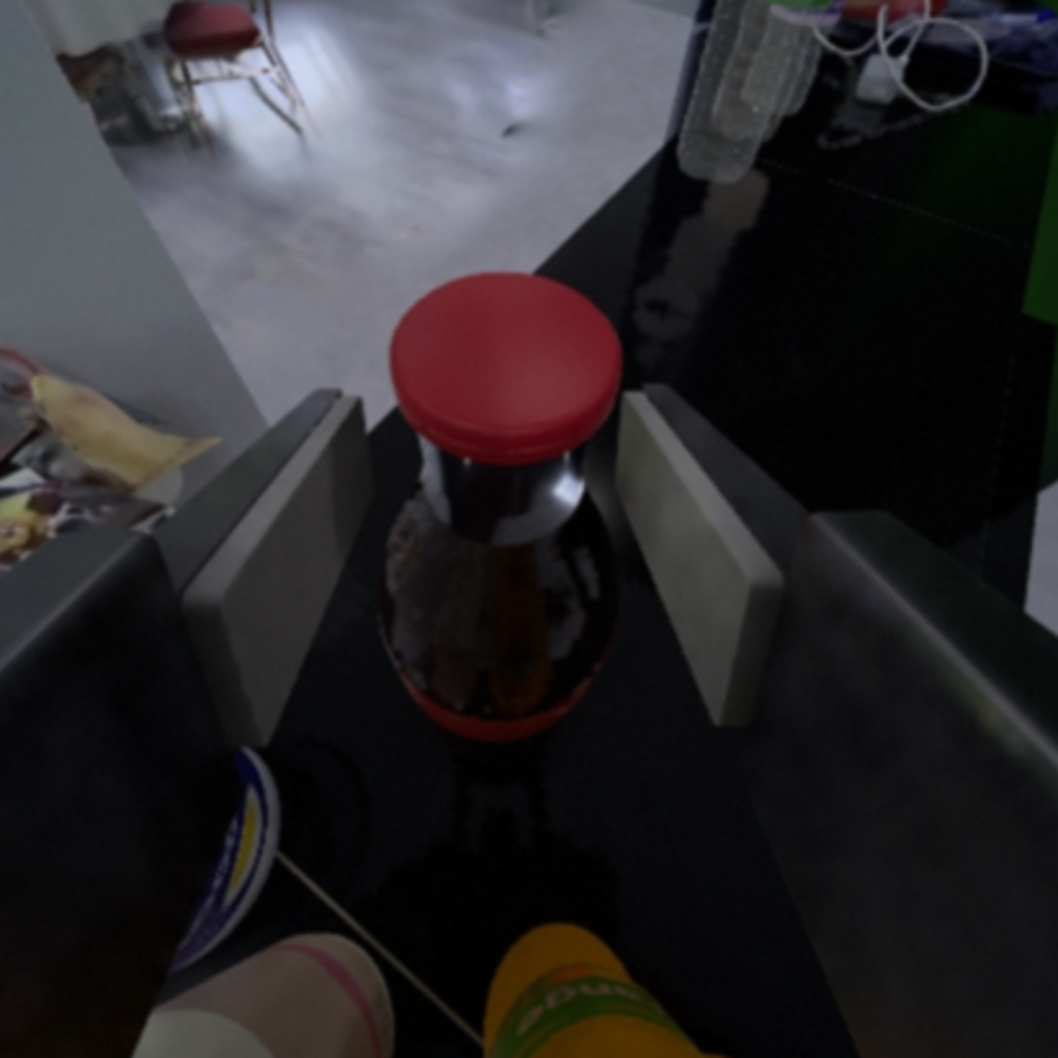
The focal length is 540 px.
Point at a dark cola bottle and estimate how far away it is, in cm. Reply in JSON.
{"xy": [498, 675], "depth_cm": 9.8}
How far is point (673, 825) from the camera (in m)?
0.207
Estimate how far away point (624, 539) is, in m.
0.275
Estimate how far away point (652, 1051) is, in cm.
8.9
